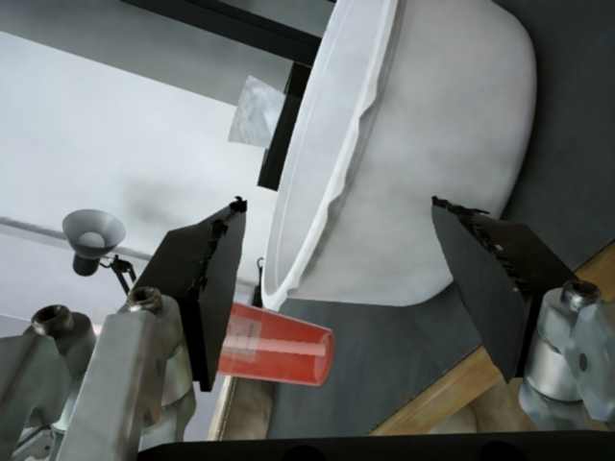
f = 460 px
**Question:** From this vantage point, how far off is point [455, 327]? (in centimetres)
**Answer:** It's 23.8 centimetres away.

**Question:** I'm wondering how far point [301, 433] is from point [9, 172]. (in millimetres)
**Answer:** Somewhere around 982 millimetres.

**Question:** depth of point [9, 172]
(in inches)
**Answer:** Estimated at 42.0 inches.

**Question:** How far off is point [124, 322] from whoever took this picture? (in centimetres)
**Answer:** I'd say 5.9 centimetres.

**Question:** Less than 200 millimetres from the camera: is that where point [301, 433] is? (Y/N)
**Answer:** N

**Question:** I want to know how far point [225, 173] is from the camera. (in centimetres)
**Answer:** It's 102.3 centimetres away.

